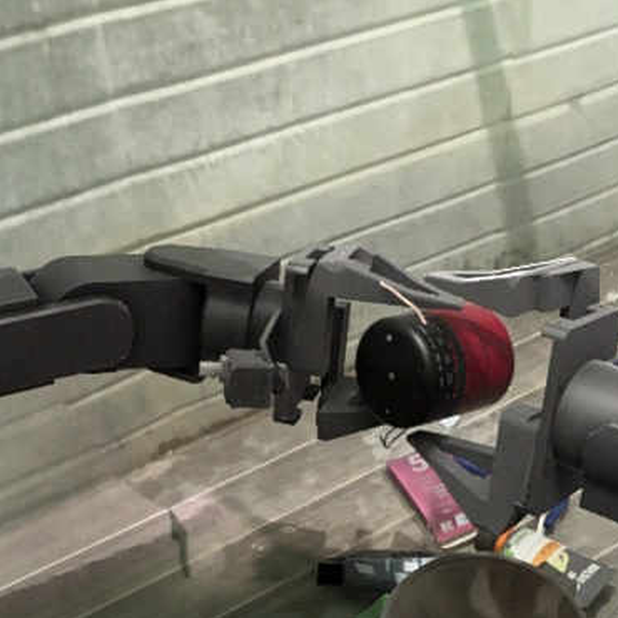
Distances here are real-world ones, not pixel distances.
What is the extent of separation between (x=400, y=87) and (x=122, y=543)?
469mm

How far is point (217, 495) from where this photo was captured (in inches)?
36.94

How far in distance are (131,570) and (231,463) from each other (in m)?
0.146

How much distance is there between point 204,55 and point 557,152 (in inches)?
17.03

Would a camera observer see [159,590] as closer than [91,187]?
No

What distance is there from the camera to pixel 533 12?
92.5 centimetres

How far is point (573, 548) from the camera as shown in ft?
2.862

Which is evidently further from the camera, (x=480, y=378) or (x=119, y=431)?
(x=119, y=431)

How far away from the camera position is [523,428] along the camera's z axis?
1.631ft

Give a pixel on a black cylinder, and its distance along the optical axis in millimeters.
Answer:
(396, 359), 567 millimeters

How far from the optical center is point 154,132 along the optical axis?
2.571 ft

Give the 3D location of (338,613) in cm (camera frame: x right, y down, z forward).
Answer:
(2.4, 25.5, 83.2)

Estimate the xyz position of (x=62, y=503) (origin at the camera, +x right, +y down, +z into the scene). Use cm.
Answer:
(-22.8, 18.0, 93.7)

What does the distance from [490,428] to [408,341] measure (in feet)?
1.512

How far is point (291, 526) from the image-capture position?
90.5cm

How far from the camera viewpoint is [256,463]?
967 mm

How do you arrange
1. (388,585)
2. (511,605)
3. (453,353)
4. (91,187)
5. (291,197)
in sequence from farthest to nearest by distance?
(291,197)
(388,585)
(91,187)
(511,605)
(453,353)

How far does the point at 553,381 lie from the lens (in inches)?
19.00

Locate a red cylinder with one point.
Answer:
(493, 356)
